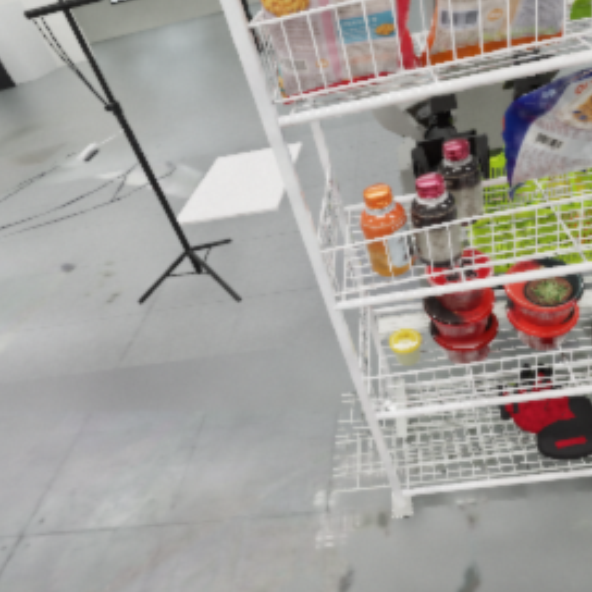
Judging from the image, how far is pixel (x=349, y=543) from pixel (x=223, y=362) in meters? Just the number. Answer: 0.71
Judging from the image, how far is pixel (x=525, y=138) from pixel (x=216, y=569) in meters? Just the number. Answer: 1.08
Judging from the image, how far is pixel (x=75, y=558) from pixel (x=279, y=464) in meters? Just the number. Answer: 0.51
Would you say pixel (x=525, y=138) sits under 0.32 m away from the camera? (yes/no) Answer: no
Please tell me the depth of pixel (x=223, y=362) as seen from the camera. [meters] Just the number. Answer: 1.62
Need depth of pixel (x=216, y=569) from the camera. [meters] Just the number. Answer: 1.15
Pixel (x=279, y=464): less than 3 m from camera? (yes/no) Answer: yes
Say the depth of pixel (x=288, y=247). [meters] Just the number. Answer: 2.01
